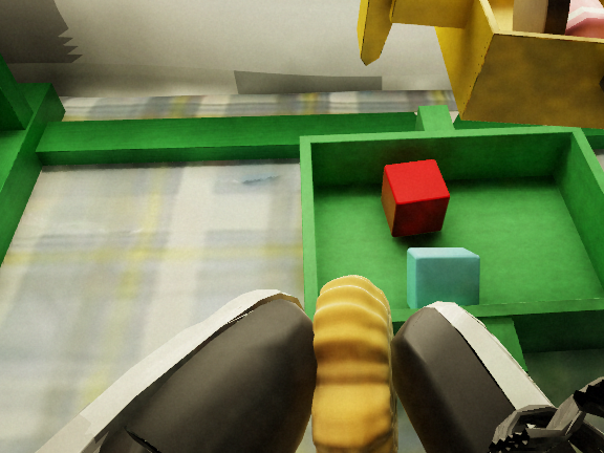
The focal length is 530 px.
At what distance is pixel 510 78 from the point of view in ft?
0.491

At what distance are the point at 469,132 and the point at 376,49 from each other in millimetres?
128

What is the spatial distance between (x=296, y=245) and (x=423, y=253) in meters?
0.080

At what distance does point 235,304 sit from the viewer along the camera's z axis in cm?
9.4

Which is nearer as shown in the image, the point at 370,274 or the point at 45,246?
the point at 370,274

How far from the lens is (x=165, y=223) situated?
30.7cm

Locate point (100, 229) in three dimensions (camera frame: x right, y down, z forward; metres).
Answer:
(-0.113, 0.001, 0.307)

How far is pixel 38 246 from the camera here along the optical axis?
0.302m

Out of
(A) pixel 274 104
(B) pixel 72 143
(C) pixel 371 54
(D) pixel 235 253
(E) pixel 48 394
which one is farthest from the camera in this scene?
(A) pixel 274 104

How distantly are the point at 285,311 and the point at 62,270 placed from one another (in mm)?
232

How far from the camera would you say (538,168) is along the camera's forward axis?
11.98 inches

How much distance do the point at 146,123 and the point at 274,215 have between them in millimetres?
107

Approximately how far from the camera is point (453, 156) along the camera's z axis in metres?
0.296

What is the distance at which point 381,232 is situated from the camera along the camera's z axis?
0.289 meters

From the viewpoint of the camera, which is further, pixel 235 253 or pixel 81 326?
pixel 235 253

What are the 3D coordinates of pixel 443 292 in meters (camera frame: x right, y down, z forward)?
(0.062, 0.029, 0.230)

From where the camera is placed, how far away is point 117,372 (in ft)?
0.828

